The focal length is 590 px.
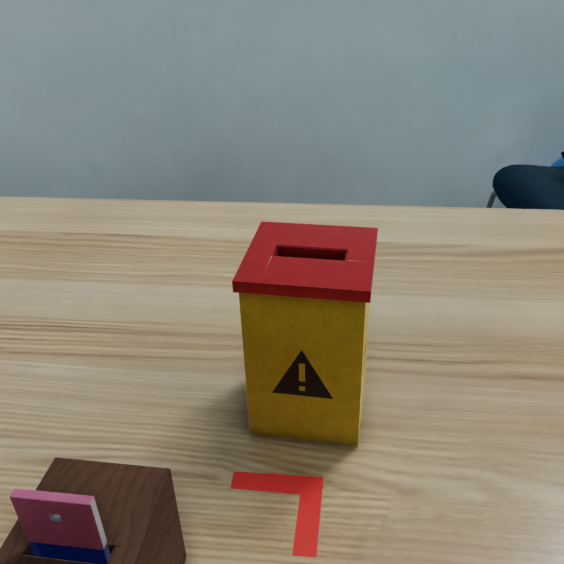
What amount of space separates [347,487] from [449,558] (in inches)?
2.11

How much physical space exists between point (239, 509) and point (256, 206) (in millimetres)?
331

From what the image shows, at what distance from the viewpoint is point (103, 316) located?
40.5cm

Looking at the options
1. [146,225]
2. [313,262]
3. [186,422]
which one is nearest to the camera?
[313,262]

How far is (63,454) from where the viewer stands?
30.1cm

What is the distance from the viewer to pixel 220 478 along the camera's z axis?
28.5 cm

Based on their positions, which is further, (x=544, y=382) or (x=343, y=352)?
(x=544, y=382)

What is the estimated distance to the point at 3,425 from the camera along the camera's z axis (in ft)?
1.049

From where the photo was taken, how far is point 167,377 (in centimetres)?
35.0

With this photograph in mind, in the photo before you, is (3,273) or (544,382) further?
(3,273)

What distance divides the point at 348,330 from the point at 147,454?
12.3 cm

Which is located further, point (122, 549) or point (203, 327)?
point (203, 327)

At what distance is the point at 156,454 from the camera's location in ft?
0.982

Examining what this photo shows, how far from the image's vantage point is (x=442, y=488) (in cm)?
27.7

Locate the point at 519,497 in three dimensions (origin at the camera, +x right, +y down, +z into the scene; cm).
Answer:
(10.8, 9.8, 27.1)

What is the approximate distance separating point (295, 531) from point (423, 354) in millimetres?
145

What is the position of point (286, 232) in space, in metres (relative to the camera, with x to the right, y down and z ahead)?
(0.002, -0.025, 0.297)

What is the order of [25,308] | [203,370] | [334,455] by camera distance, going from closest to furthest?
1. [334,455]
2. [203,370]
3. [25,308]

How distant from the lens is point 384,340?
1.228 feet

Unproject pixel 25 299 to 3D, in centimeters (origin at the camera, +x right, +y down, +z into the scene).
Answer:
(-18.4, 1.2, 42.7)

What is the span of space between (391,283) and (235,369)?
0.466ft

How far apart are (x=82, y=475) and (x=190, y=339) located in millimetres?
165

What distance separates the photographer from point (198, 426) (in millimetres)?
315
